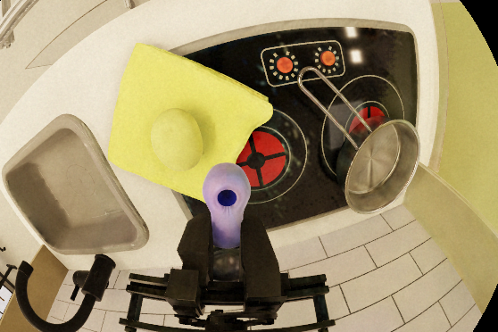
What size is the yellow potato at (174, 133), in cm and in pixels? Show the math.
Real size ≈ 4.1 cm
Edges: (166, 109), (186, 170)
Apparent size = √((186 − 166)² + (170 − 109)²) = 64 px
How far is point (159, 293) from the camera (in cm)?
7.8
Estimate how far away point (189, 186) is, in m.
0.167
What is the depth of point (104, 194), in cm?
26.0
